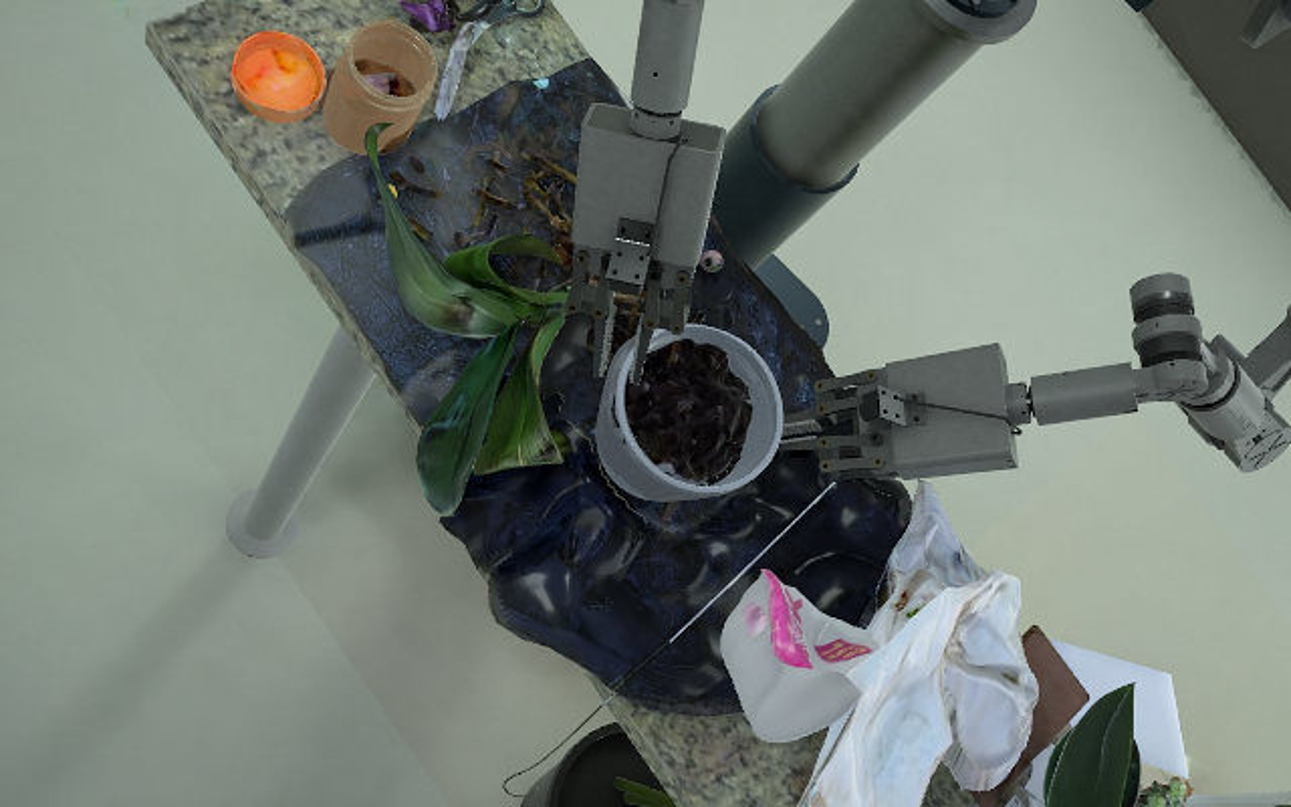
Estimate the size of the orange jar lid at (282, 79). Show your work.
True span ~ 7.9 cm
Edges: (234, 55), (320, 98)
Apparent span = sqrt((320 - 234)**2 + (98 - 55)**2) = 96 px
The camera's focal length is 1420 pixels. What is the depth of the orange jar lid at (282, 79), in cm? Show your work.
Depth = focal length * true span / apparent span = 1420 * 7.9 / 96 = 116.9 cm
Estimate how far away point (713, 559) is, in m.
1.216
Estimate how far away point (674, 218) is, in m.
1.002
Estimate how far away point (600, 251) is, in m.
1.038
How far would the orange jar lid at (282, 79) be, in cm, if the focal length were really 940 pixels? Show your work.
Depth = focal length * true span / apparent span = 940 * 7.9 / 96 = 77.4 cm
